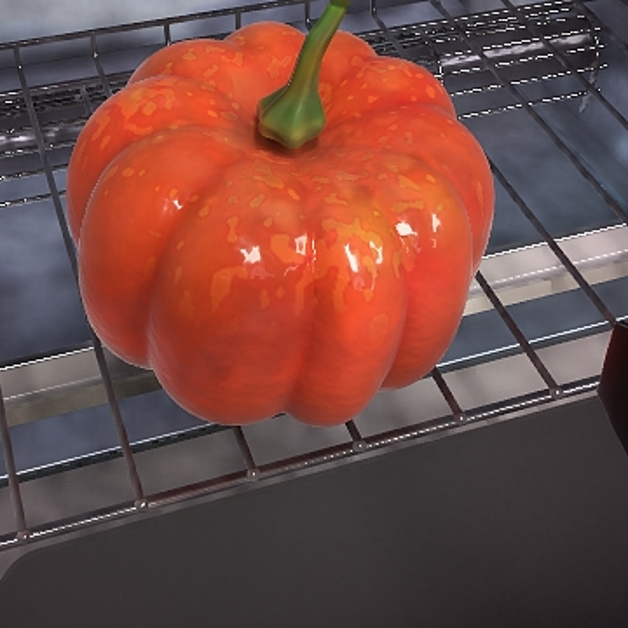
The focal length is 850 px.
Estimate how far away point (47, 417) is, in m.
0.223
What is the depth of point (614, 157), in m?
0.319
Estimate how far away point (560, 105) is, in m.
0.340
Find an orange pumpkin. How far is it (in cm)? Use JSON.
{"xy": [252, 283], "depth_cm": 13.5}
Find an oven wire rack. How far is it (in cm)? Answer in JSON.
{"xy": [358, 445], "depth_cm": 17.1}
